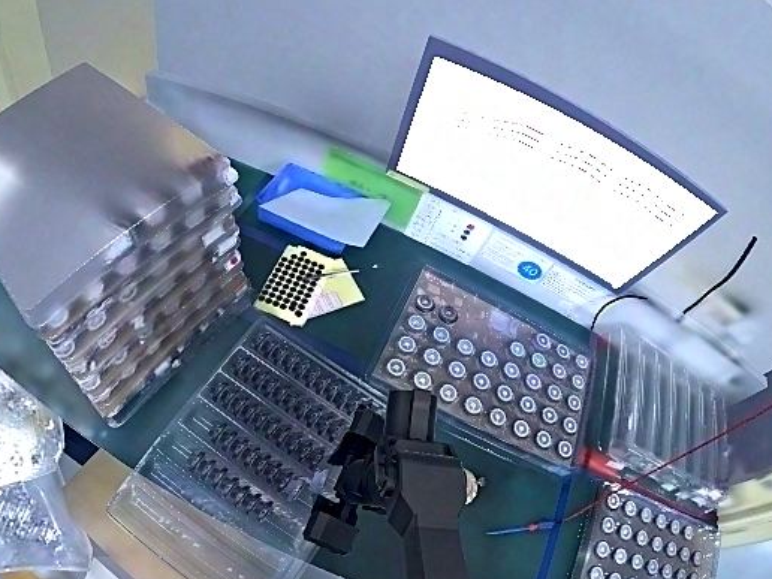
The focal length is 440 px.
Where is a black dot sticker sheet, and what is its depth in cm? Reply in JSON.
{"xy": [293, 296], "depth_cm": 78.1}
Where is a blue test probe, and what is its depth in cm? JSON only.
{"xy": [539, 525], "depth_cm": 67.7}
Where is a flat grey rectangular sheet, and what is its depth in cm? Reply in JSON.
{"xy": [24, 184], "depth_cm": 39.7}
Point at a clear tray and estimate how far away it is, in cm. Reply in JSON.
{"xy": [476, 308], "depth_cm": 84.2}
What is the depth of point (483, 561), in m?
0.639
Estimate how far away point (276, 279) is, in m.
0.789
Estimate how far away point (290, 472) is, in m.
0.611
